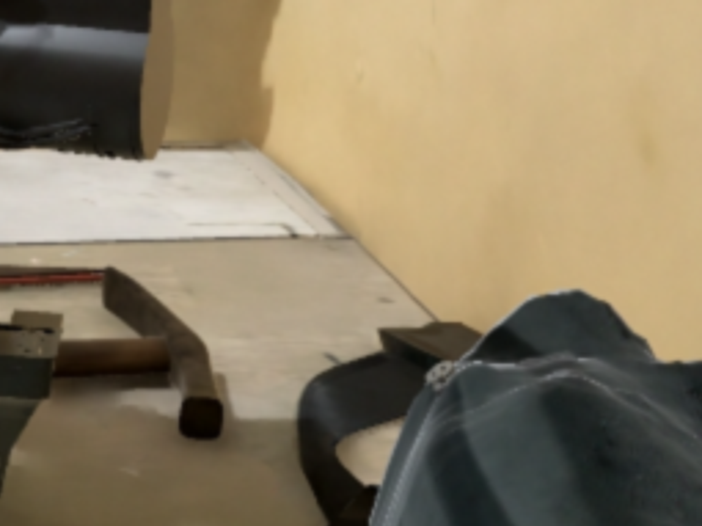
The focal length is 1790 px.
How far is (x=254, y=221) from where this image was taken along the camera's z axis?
112.5 cm

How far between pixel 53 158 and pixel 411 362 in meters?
0.378

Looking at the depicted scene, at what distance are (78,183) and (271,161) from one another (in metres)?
0.152

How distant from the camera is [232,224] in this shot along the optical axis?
111.5 centimetres

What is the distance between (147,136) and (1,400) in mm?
116

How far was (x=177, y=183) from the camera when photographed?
3.877ft

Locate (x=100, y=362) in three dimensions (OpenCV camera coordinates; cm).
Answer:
(-12.1, 4.8, 85.6)

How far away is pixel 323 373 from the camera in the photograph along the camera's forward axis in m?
0.907

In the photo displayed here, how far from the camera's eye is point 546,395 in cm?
54.4

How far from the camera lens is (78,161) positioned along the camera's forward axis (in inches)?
47.39

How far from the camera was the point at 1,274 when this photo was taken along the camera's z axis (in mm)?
969

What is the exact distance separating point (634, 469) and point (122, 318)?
46.5 centimetres

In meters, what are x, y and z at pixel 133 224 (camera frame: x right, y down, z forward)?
(-0.134, -0.024, 1.095)

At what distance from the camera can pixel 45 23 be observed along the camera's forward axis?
625 mm
